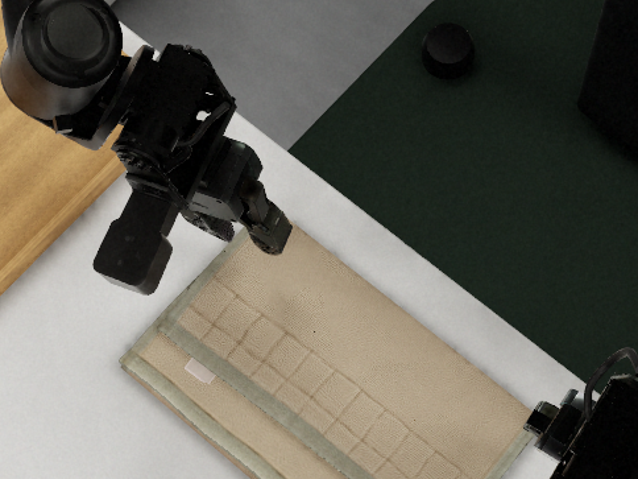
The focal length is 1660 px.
Can you measure the wooden tray at (8,269) to the beige towel at (301,403)? Use metres.

~0.30 m

How far would I have to move to get from the surface at (81,405) to the surface at (178,447) in a straight line? Use metres.

~0.10 m

Range to the wooden tray at (8,269)? Use metres.

~1.55 m

What's the as-the-crow-flies distance from the surface at (479,151) to the surface at (355,407)? Use metres.

~0.66 m

Is it the surface at (516,182) or the beige towel at (301,403) that's farther from the camera?

The surface at (516,182)

Between the surface at (91,112) and the surface at (516,182), how far is it? Use metres.

~0.86 m

depth check: the surface at (479,151) beyond the surface at (81,405)?

Yep

How far does the surface at (91,112) lie from the point of view of this shot? Use metres.

~1.31 m

